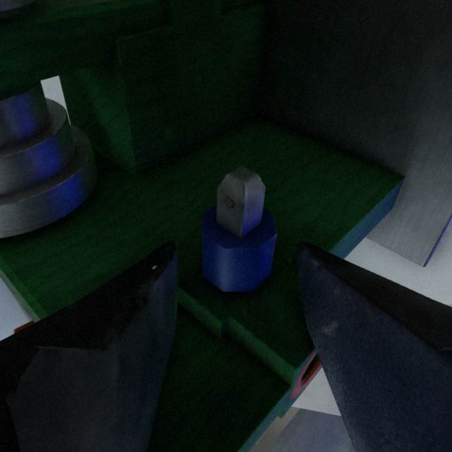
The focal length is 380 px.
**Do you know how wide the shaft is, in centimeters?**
2.0 cm

